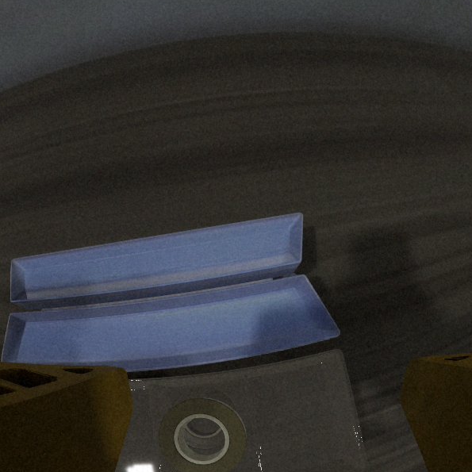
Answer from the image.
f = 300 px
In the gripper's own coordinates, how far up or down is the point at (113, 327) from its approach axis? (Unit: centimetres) Down 4.9 cm.
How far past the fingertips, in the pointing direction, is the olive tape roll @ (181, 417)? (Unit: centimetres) 8.5 cm.
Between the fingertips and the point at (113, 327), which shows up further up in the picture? The point at (113, 327).
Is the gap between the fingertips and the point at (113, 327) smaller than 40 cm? Yes.
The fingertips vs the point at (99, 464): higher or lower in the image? Higher.
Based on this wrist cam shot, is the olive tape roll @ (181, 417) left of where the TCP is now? Yes.
